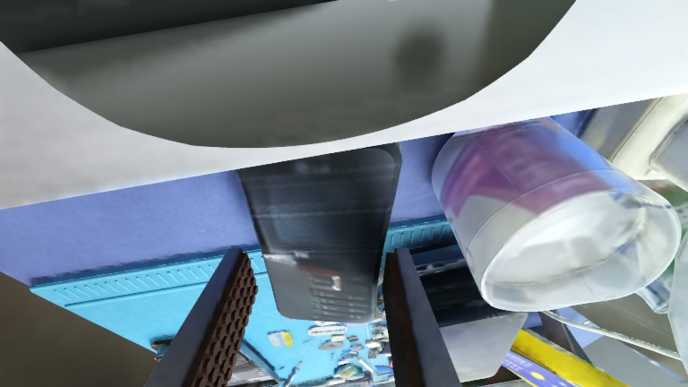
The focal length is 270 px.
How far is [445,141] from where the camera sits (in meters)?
0.14

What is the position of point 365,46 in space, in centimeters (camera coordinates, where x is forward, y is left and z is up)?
(4.7, -0.4, 2.6)

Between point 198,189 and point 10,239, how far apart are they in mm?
117

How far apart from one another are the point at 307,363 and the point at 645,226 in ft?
1.23

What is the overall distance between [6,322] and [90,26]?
196.1 cm

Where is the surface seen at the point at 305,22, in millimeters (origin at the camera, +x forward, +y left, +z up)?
(66, 10, 43)

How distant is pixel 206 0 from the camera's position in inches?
3.11

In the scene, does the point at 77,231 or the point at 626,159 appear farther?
the point at 77,231

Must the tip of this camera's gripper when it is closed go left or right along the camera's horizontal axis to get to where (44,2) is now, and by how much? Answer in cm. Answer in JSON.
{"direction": "left", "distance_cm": 7.6}

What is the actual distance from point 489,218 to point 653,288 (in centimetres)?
15.2

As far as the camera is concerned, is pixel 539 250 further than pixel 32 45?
Yes

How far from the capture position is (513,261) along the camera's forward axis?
11.3cm

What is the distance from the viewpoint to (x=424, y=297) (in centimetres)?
7.5

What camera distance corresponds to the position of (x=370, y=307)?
113 mm

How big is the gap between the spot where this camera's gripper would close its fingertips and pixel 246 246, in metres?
0.10

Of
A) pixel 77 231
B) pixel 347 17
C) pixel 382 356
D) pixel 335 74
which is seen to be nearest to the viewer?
pixel 335 74

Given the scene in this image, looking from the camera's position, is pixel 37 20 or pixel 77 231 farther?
pixel 77 231

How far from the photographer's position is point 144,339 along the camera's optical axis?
0.25 metres

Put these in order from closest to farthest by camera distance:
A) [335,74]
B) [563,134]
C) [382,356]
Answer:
[335,74] < [563,134] < [382,356]

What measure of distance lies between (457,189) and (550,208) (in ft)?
0.13

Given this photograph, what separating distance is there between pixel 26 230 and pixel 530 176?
9.89 inches

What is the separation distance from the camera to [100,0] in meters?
0.08

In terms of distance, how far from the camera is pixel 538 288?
128mm

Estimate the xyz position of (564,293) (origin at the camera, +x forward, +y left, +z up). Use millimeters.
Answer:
(126, -105, -47)

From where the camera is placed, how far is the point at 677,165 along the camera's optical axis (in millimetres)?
110

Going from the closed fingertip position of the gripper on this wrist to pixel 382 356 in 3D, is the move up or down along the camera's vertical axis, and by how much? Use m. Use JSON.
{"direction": "down", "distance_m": 0.206}

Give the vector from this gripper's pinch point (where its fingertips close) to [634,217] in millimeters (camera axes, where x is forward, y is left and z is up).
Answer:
(2, -118, 18)
